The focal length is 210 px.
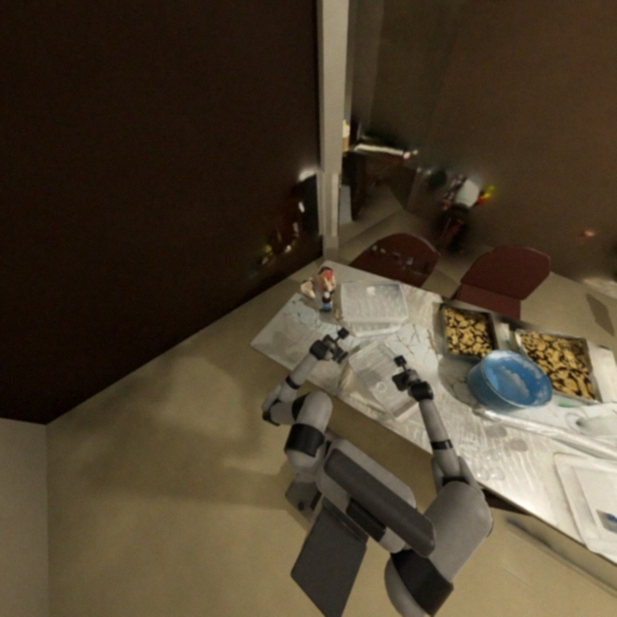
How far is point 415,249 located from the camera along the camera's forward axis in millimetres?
1639

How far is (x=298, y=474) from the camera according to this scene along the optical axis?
134.5 centimetres

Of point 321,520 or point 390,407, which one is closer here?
point 321,520

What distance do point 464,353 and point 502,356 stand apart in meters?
0.154

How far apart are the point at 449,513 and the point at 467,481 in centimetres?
30.1

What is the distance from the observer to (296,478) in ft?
4.368

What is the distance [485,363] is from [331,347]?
0.855 meters

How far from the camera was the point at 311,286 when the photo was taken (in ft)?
4.918

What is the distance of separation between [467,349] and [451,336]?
9.7cm

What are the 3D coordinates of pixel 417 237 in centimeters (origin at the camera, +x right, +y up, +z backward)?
(79.8, 52.1, -156.6)

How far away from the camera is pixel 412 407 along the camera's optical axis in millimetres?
995

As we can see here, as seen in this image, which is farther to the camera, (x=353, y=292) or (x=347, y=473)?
(x=353, y=292)

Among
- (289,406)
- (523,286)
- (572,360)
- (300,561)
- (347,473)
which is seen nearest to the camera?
(347,473)

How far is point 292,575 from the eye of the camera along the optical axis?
0.425 m

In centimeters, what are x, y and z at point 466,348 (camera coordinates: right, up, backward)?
(85.6, -21.6, -115.8)

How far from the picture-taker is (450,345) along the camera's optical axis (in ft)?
3.862

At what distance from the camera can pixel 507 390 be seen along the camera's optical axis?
1.034 meters
